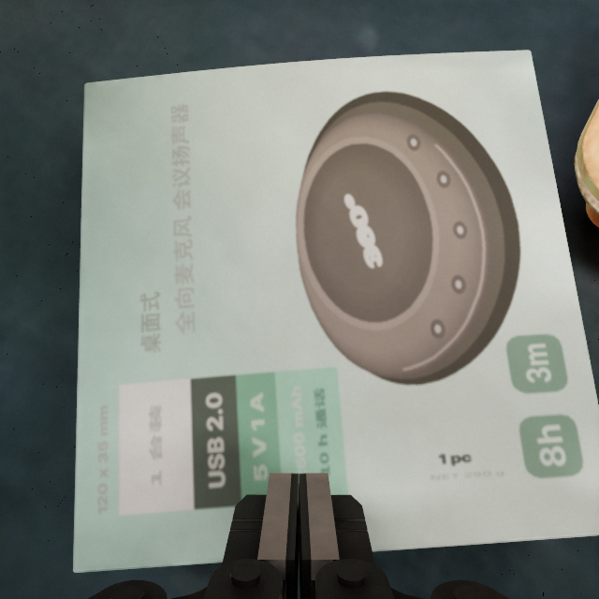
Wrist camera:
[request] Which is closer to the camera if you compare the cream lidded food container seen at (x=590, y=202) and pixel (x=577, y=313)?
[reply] pixel (x=577, y=313)
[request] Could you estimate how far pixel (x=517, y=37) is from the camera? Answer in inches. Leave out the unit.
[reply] 13.4
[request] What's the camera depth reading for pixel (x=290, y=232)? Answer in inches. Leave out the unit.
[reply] 8.3
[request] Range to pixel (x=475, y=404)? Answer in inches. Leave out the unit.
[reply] 7.7
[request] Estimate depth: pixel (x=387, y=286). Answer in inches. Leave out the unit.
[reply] 8.1
